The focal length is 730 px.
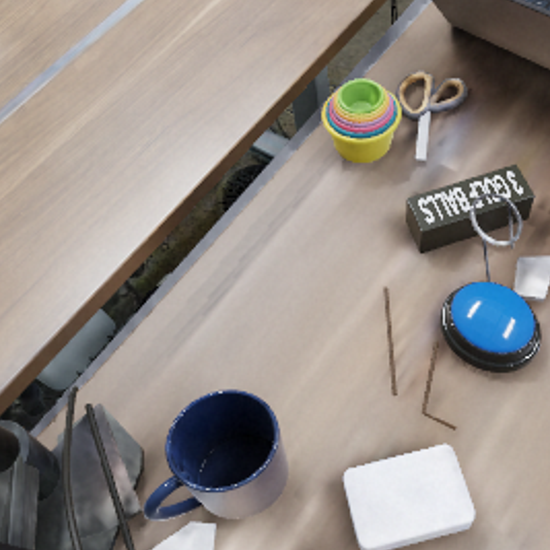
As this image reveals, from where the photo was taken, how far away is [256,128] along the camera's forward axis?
0.802 metres

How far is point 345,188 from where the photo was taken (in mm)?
800

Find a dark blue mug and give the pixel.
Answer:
(227,474)

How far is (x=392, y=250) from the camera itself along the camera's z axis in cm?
75.2

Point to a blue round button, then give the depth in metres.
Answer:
(485,326), 0.655 metres

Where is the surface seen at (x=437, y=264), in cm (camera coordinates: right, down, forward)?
(16.7, -1.2, 73.6)

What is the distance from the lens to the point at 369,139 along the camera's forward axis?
76.6cm

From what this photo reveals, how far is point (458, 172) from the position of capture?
79.2 centimetres

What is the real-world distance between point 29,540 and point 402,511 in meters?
0.289

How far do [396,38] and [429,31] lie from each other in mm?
43

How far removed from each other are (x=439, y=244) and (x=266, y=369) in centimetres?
21.7

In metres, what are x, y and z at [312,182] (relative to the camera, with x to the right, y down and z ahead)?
(0.043, -0.106, 0.810)

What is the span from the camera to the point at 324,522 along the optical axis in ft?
2.048

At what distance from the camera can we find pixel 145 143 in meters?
0.801

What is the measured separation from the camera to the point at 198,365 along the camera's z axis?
0.713 meters
